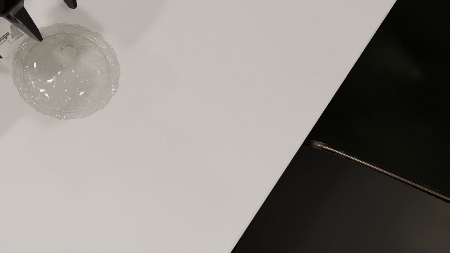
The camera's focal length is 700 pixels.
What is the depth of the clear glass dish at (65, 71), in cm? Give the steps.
Actual size ≈ 12.9 cm
Edge pixels: (12, 71), (120, 71)
Size in pixels = 120 - 12 = 108 px
Depth = focal length * actual size / size in pixels = 700 * 12.9 / 108 = 83.6 cm
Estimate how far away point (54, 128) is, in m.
0.807
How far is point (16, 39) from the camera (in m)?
0.846
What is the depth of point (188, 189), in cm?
79.8
